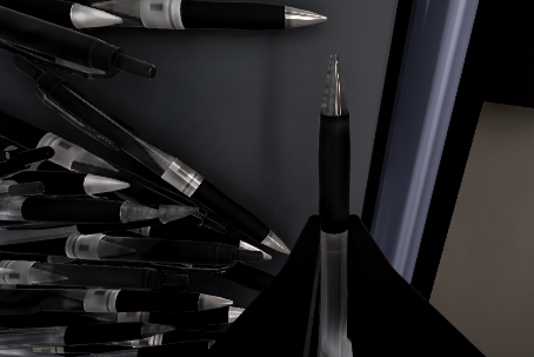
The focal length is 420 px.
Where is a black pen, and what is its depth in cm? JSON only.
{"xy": [98, 58], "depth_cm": 13.0}
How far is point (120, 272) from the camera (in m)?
0.196
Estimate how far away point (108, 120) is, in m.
0.174
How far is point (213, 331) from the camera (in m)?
0.226
